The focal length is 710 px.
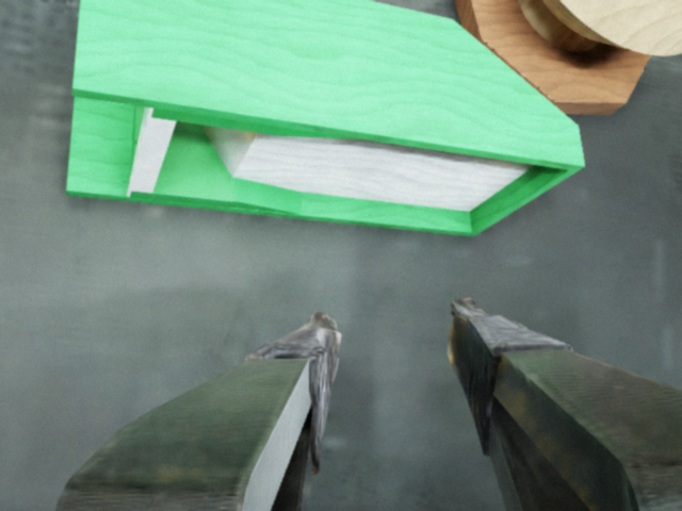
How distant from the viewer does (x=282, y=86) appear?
169 mm

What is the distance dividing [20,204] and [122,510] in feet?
0.478

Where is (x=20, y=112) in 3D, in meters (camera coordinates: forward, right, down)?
(0.205, -0.092, -0.041)

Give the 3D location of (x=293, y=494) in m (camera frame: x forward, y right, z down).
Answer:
(0.118, -0.008, 0.040)

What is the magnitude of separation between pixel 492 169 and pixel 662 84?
0.476ft

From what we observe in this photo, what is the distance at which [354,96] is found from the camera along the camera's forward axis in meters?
0.176

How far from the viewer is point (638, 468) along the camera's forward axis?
74mm

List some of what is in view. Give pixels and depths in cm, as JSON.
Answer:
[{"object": "chute", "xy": [428, 115], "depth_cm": 18.3}]

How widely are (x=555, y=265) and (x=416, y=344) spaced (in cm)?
6.7

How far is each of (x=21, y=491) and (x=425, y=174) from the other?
140mm

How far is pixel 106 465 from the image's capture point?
0.080 metres

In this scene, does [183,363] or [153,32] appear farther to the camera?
[183,363]

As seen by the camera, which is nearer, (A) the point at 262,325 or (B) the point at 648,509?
(B) the point at 648,509

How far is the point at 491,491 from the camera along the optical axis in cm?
22.2

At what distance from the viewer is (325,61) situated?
0.176 metres

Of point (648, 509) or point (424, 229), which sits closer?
point (648, 509)

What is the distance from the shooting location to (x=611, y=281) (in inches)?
10.51

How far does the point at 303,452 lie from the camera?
4.88 inches
